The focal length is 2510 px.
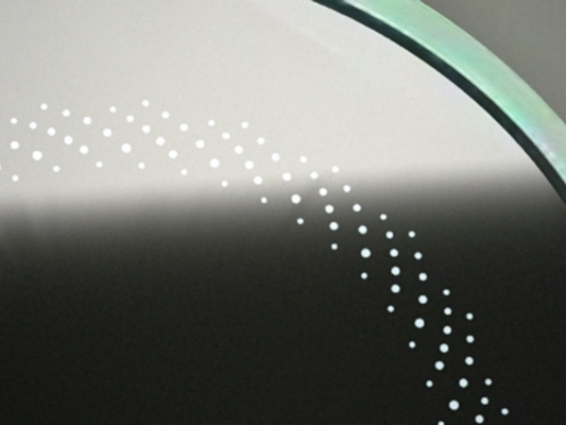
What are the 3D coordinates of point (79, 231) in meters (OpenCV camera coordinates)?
(-0.045, 0.004, 0.558)

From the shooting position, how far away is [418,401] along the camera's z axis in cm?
55.6

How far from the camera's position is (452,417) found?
1.822ft

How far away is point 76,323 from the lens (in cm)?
55.3

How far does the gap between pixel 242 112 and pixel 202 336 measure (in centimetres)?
5.3

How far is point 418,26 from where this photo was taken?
0.581m

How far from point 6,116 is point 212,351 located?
7.0 centimetres

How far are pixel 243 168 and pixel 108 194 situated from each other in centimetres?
3.1

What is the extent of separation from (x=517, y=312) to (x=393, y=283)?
29 mm

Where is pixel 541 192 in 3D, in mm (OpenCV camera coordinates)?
(59, -4, 571)

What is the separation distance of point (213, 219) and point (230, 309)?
0.069 ft

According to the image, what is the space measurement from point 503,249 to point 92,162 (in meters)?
0.095

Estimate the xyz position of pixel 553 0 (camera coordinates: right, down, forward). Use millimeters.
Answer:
(71, -56, 660)

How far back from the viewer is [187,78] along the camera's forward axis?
1.869 feet

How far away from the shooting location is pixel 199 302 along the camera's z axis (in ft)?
1.826

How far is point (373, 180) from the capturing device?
0.568 metres

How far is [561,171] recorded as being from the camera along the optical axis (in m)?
0.573

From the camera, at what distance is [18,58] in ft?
1.860
